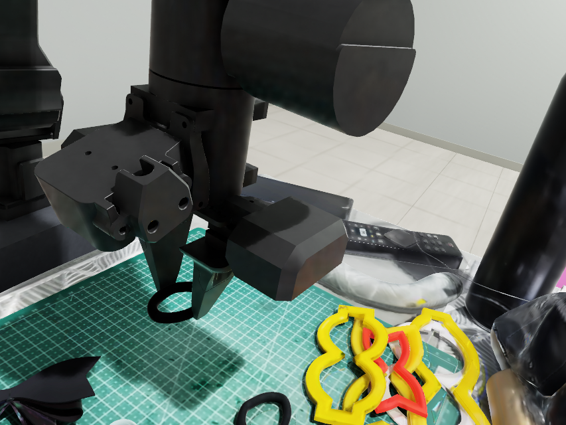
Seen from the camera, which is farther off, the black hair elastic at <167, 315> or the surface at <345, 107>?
the black hair elastic at <167, 315>
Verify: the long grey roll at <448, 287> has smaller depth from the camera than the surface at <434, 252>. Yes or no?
yes
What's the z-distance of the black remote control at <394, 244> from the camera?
~516 millimetres
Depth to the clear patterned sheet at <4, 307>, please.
~352 millimetres
